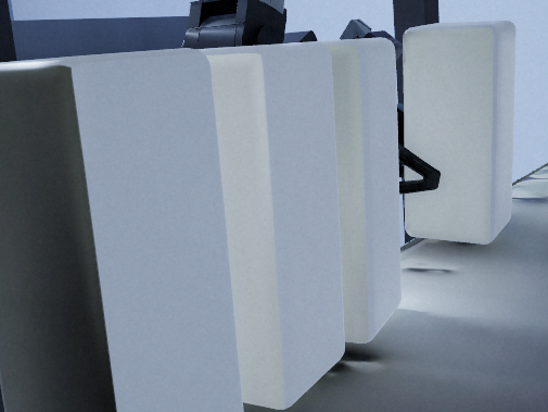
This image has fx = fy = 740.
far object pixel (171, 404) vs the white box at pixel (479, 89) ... white box at pixel (479, 89)
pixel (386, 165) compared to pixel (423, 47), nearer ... pixel (386, 165)
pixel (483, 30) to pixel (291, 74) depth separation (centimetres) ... 20.8
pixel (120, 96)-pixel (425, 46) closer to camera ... pixel (120, 96)
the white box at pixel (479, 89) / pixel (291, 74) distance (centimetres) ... 26.3
